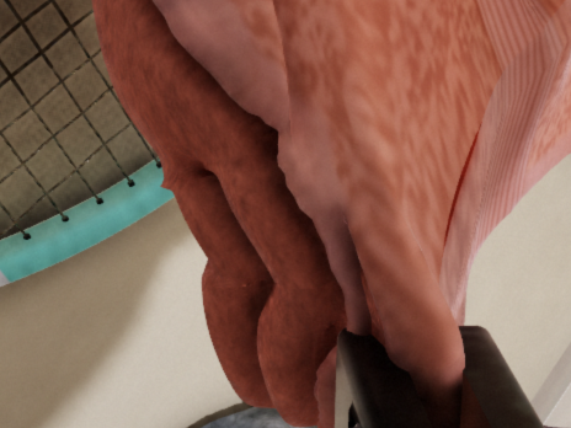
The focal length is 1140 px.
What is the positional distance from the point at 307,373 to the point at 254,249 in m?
0.022

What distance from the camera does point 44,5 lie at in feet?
1.265

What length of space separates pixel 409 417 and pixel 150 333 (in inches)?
13.69

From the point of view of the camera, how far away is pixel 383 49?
169 mm

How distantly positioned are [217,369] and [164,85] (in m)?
0.352

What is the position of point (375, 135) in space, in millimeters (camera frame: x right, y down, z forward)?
(12, -11, 158)

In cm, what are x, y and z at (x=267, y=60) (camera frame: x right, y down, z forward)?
(-0.2, -2.1, 15.7)

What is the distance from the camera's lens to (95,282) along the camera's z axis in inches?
17.87

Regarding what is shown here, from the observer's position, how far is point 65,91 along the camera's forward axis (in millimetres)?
417

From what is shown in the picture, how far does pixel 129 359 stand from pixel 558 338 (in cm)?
27.0

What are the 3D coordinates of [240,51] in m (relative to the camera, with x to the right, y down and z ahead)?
(-0.006, -0.023, 0.157)

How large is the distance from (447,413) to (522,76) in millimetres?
87

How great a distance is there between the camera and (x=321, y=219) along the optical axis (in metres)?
0.155

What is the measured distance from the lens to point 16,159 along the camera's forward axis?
0.415 metres

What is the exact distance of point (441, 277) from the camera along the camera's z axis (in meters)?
0.162

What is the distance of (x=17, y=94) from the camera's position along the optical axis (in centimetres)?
40.6

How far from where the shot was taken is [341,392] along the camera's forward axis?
0.529 feet
